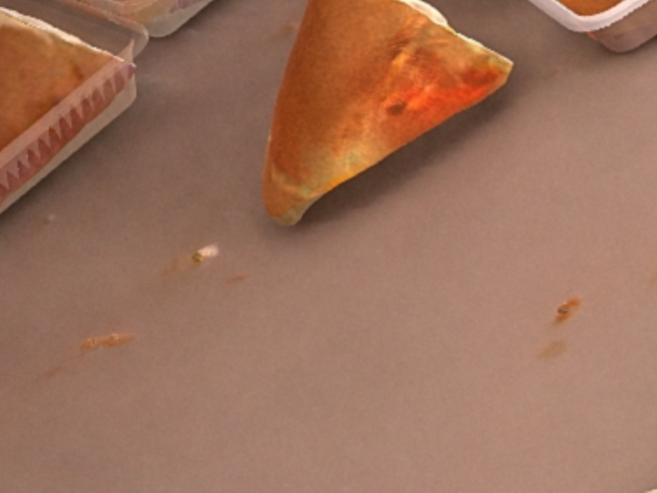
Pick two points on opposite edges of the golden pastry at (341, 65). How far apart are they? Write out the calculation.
Physical size: about 6.6 cm
Opposite edges: (305, 10), (396, 148)
Apparent size = sqrt((396 - 305)^2 + (148 - 10)^2) = 165 px
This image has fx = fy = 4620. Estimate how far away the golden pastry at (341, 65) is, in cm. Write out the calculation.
Distance from the camera = focal length * physical size / apparent size = 4620 * 6.6 / 165 = 184.8 cm
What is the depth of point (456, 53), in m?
1.824
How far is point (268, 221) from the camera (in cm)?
184.6
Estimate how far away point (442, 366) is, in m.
1.714
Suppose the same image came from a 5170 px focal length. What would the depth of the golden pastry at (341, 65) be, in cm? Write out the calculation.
Distance from the camera = focal length * physical size / apparent size = 5170 * 6.6 / 165 = 206.8 cm
